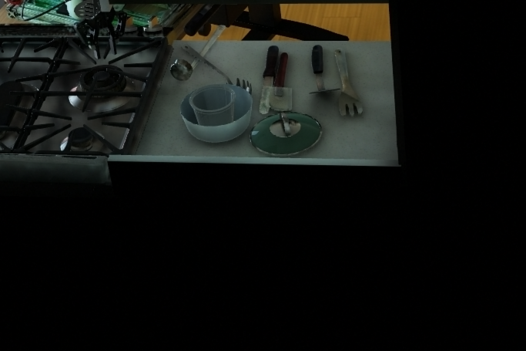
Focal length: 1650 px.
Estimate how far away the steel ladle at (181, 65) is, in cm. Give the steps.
Real span ≈ 5.6 cm
Edge pixels: (173, 61), (193, 72)
Apparent span = √((193 − 173)² + (72 − 61)²) = 23 px
Depth = focal length × real span ÷ apparent span = 1650 × 5.6 ÷ 23 = 401.7 cm
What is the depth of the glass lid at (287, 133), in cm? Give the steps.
Real span ≈ 17.4 cm
Edge pixels: (250, 133), (321, 133)
Apparent span = 321 − 250 = 71 px
Depth = focal length × real span ÷ apparent span = 1650 × 17.4 ÷ 71 = 404.4 cm
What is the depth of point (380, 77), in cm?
411.0
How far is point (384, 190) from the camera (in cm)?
370.2
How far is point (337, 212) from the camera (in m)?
3.77
